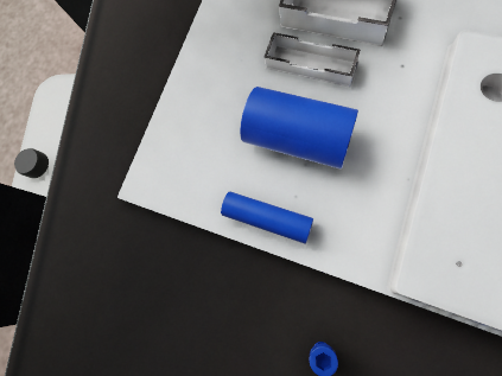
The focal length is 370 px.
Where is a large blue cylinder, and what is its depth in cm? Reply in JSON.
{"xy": [305, 134], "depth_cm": 18.9}
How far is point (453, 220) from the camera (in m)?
0.181
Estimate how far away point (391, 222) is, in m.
0.199
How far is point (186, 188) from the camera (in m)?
0.226
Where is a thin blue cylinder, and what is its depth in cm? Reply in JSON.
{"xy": [258, 218], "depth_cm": 19.8}
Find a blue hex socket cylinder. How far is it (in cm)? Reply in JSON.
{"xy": [318, 359], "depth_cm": 17.1}
